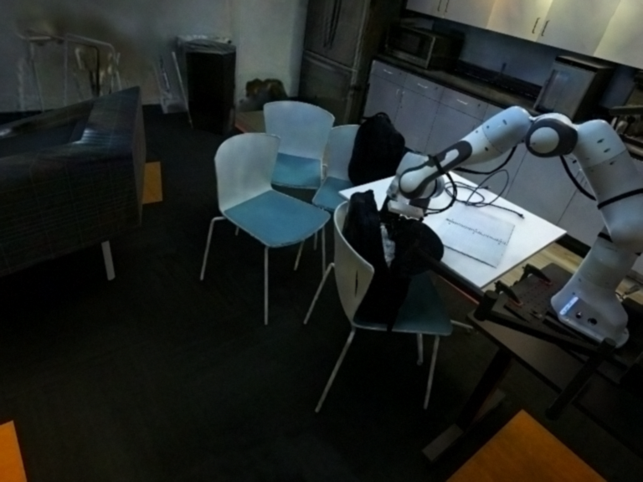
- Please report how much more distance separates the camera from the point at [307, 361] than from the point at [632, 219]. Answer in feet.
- around 3.1ft
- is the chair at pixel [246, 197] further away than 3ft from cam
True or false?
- true
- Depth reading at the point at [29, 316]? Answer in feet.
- around 6.4ft
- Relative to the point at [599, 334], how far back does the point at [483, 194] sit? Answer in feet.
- around 2.9ft
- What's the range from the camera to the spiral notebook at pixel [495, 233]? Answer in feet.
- around 5.9ft
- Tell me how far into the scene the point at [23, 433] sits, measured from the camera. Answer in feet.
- around 5.0ft
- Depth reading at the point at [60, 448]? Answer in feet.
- around 4.9ft
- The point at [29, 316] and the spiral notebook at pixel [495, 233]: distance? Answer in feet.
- around 7.1ft
